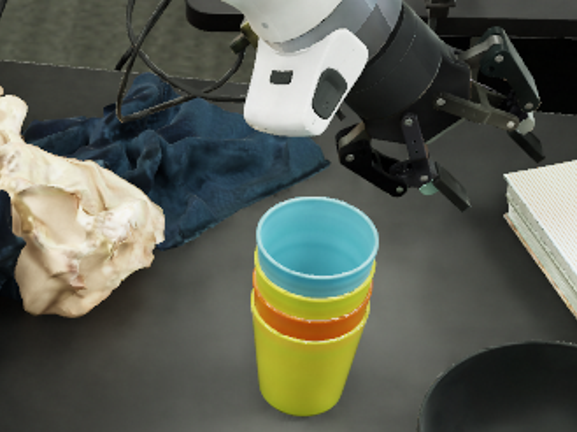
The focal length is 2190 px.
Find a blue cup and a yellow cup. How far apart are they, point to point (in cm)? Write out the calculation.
Blue cup: pixel (334, 260), depth ≈ 144.4 cm
Yellow cup: pixel (283, 301), depth ≈ 139.1 cm
Difference in the image plane ≈ 4.7 cm
Depth difference = 144.4 − 139.1 = 5.3 cm
Distance = √(difference in the image plane² + depth difference²) = √(4.7² + 5.3²) = 7.1 cm
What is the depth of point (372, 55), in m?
1.404
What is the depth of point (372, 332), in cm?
153.4
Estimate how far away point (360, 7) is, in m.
1.387
